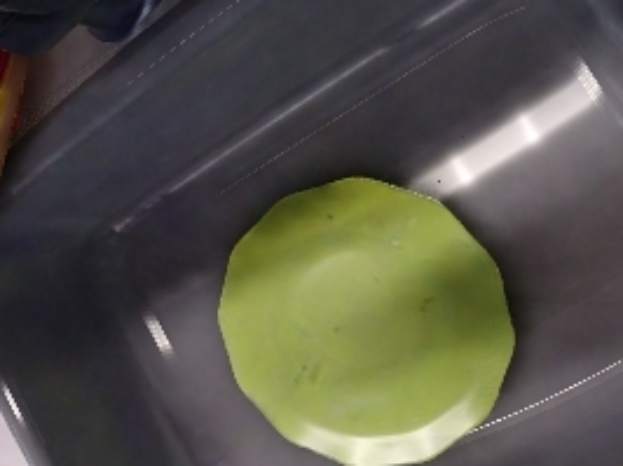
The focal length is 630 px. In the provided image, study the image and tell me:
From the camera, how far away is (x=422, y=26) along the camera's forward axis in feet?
0.602

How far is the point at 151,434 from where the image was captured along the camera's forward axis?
0.748 feet

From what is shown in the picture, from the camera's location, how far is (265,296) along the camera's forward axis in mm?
217

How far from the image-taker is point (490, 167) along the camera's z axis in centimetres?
18.8

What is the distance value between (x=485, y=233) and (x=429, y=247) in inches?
0.71

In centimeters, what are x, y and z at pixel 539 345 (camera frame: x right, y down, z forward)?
(7.2, 3.8, 19.2)

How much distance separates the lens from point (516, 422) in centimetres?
19.7

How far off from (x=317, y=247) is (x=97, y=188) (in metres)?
0.075

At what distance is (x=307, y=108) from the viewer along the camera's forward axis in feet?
0.665

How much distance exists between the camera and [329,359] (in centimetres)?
21.4

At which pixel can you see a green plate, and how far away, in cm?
(357, 359), 21.1 cm

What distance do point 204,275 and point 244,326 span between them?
26 mm

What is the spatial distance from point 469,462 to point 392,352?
47 mm

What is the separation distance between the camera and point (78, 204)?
0.670 feet

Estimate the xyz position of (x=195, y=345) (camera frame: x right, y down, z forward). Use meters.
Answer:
(-0.044, 0.044, 0.237)
